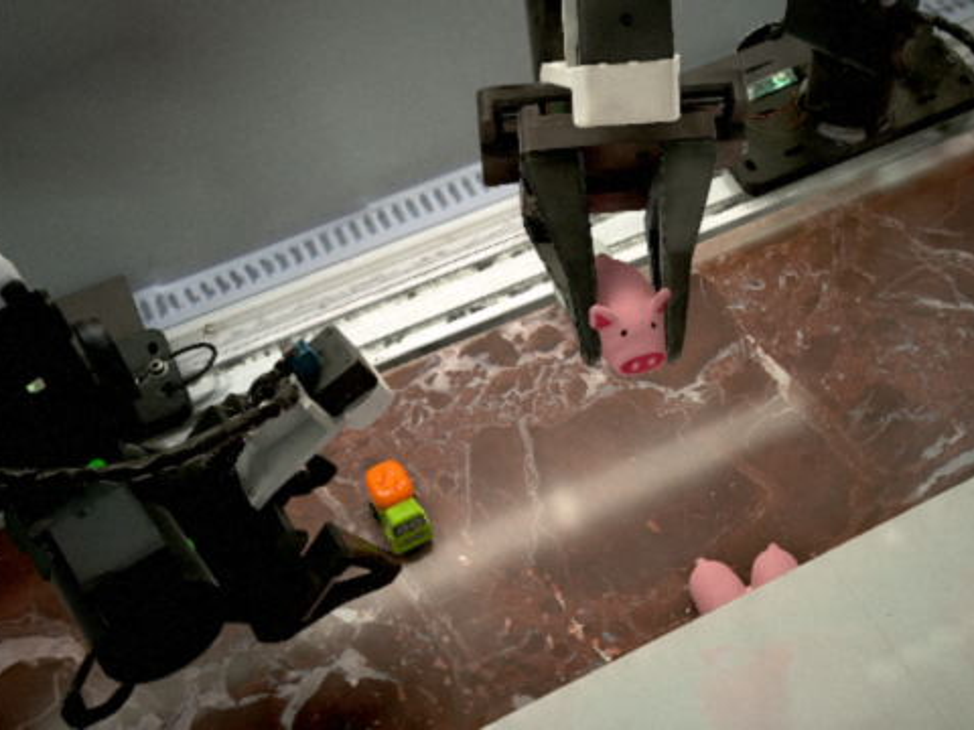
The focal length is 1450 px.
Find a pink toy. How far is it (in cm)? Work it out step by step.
Position in the image: (623, 323)
Edge pixels: (627, 374), (631, 265)
Span in the image = sqrt((631 - 627)^2 + (374 - 265)^2) = 109 px
Real span: about 4.3 cm
Depth = focal length * real span / span in the image = 1450 * 4.3 / 109 = 57.2 cm
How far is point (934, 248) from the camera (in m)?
0.999
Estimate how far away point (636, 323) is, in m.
0.536
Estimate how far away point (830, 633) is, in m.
0.477
